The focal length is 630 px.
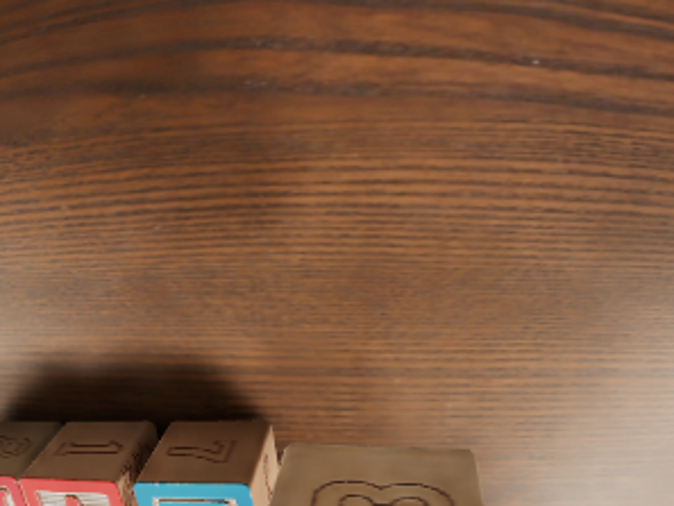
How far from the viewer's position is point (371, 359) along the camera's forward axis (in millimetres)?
158

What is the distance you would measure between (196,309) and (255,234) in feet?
0.083

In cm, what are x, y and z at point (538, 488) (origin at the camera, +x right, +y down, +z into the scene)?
(5.7, 6.6, 16.3)

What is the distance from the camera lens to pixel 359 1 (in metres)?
0.137

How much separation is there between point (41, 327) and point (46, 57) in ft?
0.238

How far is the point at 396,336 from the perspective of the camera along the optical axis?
15.6 cm

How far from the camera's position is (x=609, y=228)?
0.472ft

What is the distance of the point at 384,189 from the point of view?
147mm

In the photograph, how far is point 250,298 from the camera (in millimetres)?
156

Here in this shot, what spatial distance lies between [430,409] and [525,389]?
0.026 metres

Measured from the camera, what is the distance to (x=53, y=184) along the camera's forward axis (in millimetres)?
153

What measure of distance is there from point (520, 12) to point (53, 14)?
0.113 metres

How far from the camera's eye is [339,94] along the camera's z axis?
14.2cm

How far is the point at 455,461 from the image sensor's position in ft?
0.285

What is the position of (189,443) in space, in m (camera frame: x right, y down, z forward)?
(-0.039, 0.048, 0.154)

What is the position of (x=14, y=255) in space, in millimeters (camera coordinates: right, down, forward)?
(-89, -2, 159)
